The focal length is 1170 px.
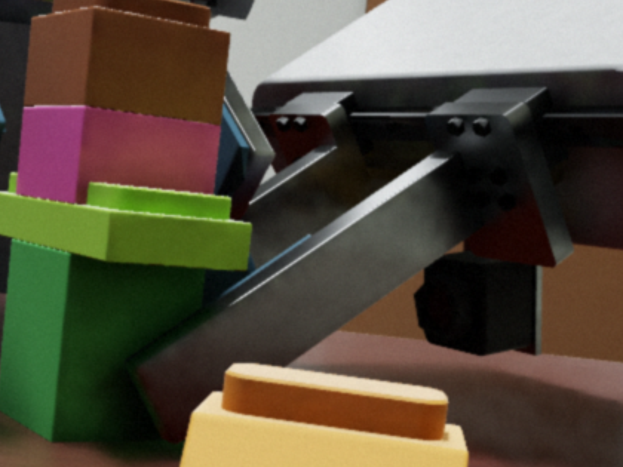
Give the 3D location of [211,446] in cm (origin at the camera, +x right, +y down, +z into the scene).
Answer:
(-1.1, 2.4, 13.1)

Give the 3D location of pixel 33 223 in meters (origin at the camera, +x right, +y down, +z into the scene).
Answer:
(-0.059, -0.002, 0.244)

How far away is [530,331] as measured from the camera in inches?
12.21

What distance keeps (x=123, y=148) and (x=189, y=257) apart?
2.7 centimetres

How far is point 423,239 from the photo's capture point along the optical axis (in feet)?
0.88

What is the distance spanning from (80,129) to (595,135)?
0.11 m

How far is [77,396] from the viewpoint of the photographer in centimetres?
23.2

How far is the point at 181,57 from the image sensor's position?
9.41 inches

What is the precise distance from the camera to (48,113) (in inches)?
9.50

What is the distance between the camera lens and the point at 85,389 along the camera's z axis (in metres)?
0.23

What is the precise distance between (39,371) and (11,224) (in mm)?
37

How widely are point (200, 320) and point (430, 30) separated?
0.12 meters

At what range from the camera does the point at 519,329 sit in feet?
1.01

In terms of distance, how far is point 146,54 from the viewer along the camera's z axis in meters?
0.23
